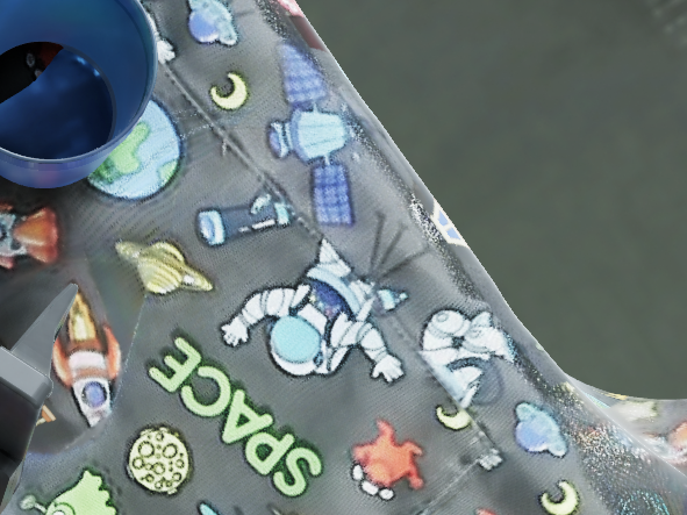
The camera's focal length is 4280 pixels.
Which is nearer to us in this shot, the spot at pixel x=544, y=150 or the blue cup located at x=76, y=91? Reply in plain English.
The blue cup located at x=76, y=91 is the nearer one.

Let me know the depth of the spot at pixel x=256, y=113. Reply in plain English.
The spot at pixel x=256, y=113 sits about 1.57 metres away.

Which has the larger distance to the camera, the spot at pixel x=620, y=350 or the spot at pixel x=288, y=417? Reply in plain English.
The spot at pixel x=620, y=350 lies farther out.

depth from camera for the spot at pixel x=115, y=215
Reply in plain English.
Maybe 1.56 metres.

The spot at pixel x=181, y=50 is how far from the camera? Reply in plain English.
It's about 1.57 metres away.

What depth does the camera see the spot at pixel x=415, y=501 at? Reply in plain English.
Depth: 1.55 metres.

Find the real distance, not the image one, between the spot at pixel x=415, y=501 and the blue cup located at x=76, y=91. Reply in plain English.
Roughly 0.19 metres.

